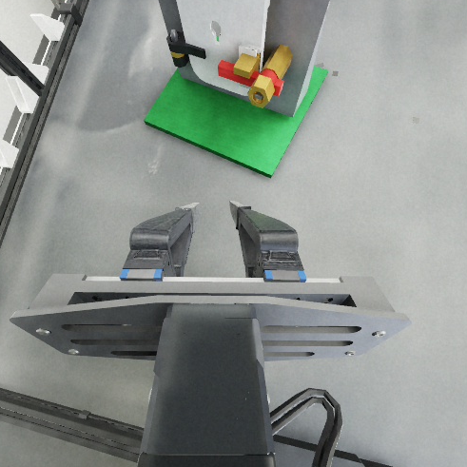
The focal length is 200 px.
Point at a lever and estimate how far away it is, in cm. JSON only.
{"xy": [225, 70], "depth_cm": 20.3}
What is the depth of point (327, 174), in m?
0.252
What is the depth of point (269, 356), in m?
0.103
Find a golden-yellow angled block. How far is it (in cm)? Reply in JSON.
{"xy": [247, 61], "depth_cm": 19.2}
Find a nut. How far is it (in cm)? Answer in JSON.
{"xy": [260, 85], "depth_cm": 18.8}
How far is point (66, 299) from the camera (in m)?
0.084
